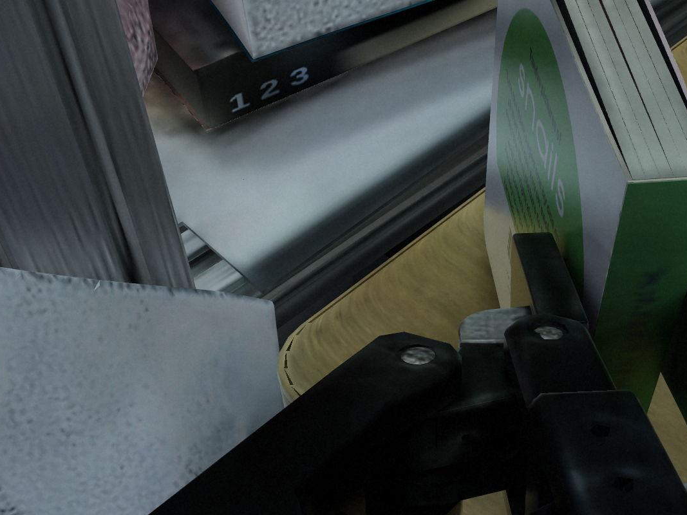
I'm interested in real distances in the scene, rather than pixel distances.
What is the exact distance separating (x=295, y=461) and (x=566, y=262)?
0.078 m

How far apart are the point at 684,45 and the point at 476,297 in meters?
0.138

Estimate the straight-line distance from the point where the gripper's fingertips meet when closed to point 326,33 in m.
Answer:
0.223

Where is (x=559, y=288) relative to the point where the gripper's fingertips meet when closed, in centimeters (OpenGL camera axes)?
(-1.4, -0.1, 2.6)

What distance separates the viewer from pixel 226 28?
38.4 centimetres

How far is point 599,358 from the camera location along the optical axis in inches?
4.67

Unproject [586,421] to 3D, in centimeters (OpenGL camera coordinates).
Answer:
(2.6, -1.8, -9.8)

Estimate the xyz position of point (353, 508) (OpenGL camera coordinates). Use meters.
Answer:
(0.001, -0.029, -0.108)

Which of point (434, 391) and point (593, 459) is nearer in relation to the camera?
point (593, 459)

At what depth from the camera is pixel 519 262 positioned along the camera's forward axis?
15.7cm

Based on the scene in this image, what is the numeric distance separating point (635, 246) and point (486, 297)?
11.7 cm

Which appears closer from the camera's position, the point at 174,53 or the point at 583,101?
the point at 583,101

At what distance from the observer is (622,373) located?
15.7 centimetres

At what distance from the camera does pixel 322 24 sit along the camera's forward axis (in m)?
0.361

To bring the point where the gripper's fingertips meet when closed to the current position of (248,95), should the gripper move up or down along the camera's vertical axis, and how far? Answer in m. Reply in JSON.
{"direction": "up", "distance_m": 0.072}

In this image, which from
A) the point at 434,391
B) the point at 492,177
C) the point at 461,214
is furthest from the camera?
the point at 461,214

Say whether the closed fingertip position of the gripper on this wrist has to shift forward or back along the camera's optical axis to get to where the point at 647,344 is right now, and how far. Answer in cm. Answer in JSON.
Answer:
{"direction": "back", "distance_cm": 1.9}

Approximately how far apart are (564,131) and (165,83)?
28.9 cm

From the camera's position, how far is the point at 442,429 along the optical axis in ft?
0.395

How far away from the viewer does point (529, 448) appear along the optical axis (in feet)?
0.356

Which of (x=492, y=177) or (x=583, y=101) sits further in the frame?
(x=492, y=177)

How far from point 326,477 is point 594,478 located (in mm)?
29

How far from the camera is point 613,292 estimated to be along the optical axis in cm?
14.1

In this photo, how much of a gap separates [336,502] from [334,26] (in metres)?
0.287

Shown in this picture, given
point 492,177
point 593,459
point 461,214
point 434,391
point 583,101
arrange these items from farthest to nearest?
point 461,214
point 492,177
point 583,101
point 434,391
point 593,459

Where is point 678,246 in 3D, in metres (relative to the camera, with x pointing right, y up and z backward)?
(0.049, 0.002, -0.134)

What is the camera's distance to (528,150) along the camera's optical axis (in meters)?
0.186
